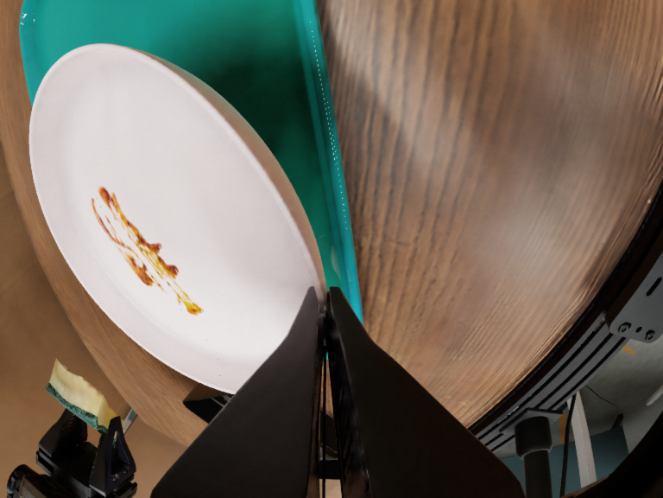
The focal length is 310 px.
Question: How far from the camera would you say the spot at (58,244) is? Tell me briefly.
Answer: Its depth is about 140 mm.

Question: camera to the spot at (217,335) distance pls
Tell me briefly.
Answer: Roughly 159 mm from the viewpoint.

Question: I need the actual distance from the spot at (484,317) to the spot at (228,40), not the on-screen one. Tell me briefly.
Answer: My estimate is 251 mm.

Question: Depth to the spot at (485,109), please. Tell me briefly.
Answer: Looks like 133 mm.

